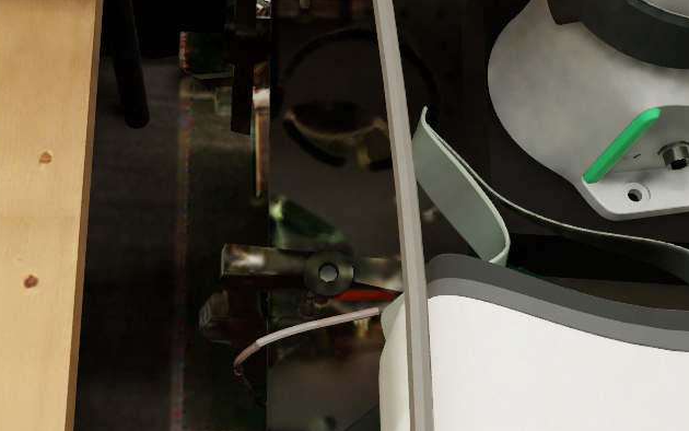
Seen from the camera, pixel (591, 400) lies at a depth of 331 mm.
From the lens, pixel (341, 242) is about 604 mm away.
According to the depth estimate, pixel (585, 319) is 362 mm from the camera.
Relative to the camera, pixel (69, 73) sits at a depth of 590 mm.
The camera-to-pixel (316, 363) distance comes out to 568 mm.
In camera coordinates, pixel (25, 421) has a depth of 494 mm.
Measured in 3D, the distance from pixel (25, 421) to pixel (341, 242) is 224 mm.
